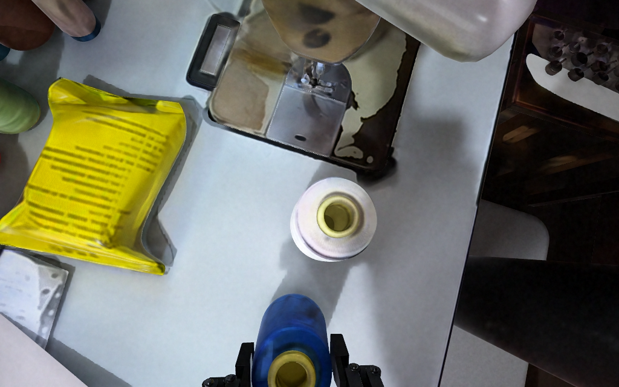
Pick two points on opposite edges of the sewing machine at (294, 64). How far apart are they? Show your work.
Physical span ≈ 20.8 cm
Edges: (203, 35), (404, 99)
Span in the image = sqrt((404 - 203)^2 + (99 - 35)^2) = 211 px
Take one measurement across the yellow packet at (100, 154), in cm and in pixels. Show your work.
Physical span ≈ 14.6 cm
Edges: (79, 259), (113, 94)
Span in the image = sqrt((113 - 79)^2 + (259 - 94)^2) = 168 px
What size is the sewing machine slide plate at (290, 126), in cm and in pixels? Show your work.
Physical span ≈ 6.3 cm
Edges: (275, 110), (338, 130)
Span in the image = sqrt((338 - 275)^2 + (130 - 110)^2) = 66 px
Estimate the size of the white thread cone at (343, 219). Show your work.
Physical span ≈ 5.5 cm
Edges: (290, 219), (377, 219)
Span in the image = 377 - 290 = 87 px
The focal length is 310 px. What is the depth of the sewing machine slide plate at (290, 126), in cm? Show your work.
Depth = focal length * physical span / span in the image = 310 * 6.3 / 66 = 29.6 cm
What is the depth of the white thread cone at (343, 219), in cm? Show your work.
Depth = focal length * physical span / span in the image = 310 * 5.5 / 87 = 19.6 cm
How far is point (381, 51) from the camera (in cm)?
31.5
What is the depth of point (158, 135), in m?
0.254
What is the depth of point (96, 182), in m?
0.231
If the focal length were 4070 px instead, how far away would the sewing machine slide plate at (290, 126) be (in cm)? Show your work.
Depth = focal length * physical span / span in the image = 4070 * 6.3 / 66 = 388.5 cm
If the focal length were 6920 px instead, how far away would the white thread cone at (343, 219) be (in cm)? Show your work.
Depth = focal length * physical span / span in the image = 6920 * 5.5 / 87 = 437.5 cm
